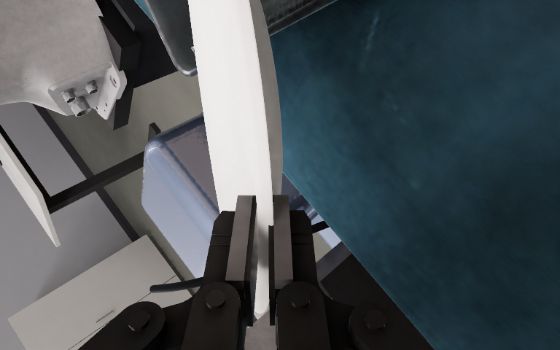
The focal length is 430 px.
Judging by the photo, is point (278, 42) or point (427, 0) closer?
point (427, 0)

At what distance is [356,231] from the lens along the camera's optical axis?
37.1cm

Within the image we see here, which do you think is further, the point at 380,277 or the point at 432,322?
the point at 380,277

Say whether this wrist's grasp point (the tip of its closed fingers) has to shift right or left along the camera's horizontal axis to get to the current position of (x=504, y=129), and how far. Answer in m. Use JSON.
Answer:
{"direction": "right", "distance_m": 0.127}

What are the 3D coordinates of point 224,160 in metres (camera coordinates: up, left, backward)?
(0.010, 0.037, -0.292)

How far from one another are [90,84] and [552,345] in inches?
21.42

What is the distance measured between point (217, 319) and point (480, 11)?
0.641ft

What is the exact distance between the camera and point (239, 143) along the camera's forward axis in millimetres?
278

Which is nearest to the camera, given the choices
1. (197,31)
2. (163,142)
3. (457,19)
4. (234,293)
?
(234,293)

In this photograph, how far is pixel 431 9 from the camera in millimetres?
230

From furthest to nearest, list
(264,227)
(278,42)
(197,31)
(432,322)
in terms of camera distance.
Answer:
1. (432,322)
2. (278,42)
3. (197,31)
4. (264,227)

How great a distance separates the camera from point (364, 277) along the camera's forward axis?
48.8 centimetres

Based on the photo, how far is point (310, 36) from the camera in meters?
0.302

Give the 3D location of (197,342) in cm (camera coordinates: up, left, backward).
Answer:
(-3.9, 1.9, -10.0)

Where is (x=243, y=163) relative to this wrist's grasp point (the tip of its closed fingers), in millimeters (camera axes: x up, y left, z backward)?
(25, 17, -127)

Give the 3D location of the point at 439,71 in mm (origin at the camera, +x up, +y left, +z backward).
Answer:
(59, -91, -244)

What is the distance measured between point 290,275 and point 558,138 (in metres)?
0.174

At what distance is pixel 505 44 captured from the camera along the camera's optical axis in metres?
0.211

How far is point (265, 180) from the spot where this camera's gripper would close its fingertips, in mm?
27

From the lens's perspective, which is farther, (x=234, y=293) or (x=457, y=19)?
(x=457, y=19)

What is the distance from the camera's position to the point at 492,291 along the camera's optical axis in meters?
0.291

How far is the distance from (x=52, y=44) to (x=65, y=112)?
0.136 m

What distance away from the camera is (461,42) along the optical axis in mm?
227

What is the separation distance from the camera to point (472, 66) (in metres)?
0.228

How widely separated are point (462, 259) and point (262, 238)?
21.3 centimetres

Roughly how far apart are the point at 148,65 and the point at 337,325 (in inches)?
21.99

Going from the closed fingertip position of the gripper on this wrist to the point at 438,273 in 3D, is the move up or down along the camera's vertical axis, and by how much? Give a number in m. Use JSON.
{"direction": "down", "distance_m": 0.055}
